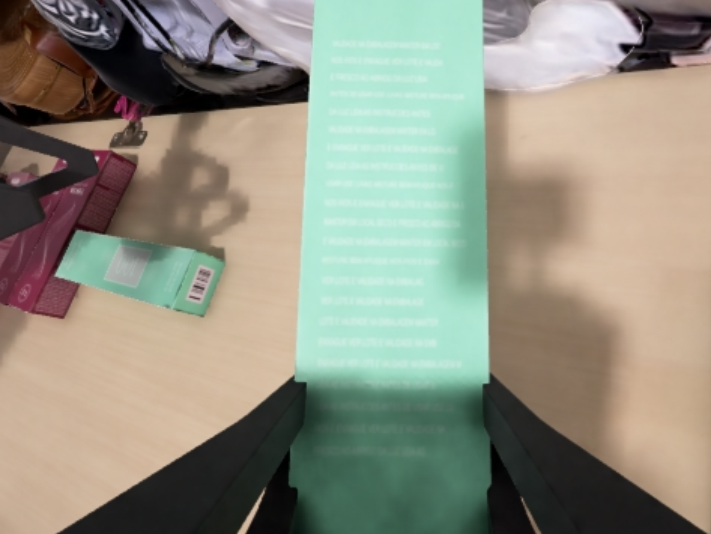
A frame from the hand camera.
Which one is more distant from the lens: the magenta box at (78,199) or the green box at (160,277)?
magenta box
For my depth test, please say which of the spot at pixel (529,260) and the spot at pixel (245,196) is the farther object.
spot at pixel (245,196)
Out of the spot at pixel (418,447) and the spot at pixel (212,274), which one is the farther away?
spot at pixel (212,274)
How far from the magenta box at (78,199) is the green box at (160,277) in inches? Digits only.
7.0
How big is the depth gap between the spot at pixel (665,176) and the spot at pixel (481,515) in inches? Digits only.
4.3
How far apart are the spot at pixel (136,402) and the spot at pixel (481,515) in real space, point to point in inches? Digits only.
13.2
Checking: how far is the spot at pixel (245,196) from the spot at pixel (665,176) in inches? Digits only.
12.3
